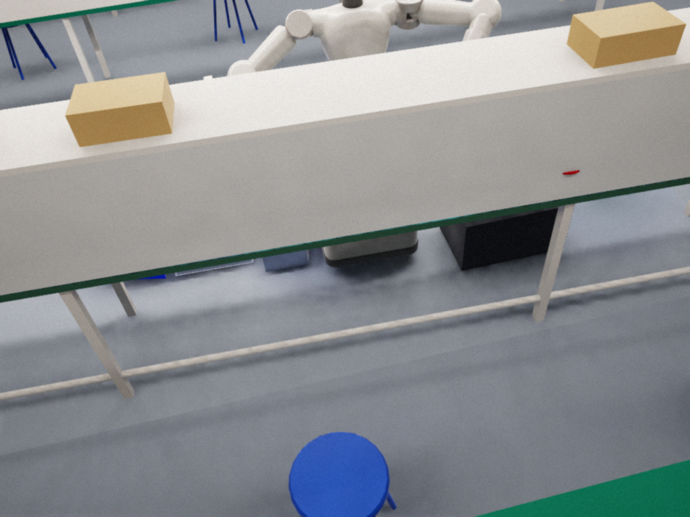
Depth reading at the point at (511, 242)? Answer: roughly 2.95 m
How far does the camera sit from the point at (515, 291)? Answer: roughly 2.89 m
Measure how far the point at (242, 454) and the point at (511, 242) are from each other. Answer: roughly 1.61 m
Estimate the depth separation of the point at (419, 445) relative to the point at (500, 46). Answer: roughly 0.35 m
Check which of the point at (246, 376) and the point at (426, 466) is farther from the camera. Answer: the point at (246, 376)
Where along the depth axis is the point at (242, 454), counting from the camera? Answer: roughly 2.39 m
